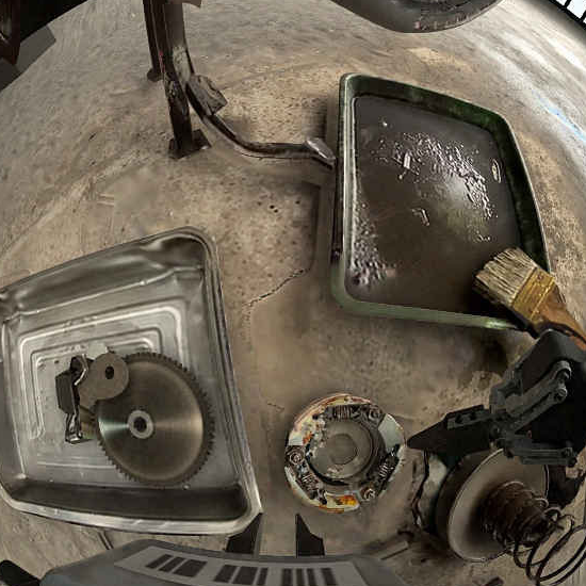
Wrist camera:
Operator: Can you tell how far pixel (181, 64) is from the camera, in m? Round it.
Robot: roughly 0.19 m
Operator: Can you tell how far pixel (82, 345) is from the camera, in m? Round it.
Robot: roughly 0.24 m
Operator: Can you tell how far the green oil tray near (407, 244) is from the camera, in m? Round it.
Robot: roughly 0.26 m
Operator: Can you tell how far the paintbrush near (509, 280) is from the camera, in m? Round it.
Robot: roughly 0.23 m
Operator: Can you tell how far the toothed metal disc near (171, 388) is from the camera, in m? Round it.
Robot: roughly 0.22 m
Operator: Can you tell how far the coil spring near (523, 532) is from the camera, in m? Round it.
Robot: roughly 0.11 m
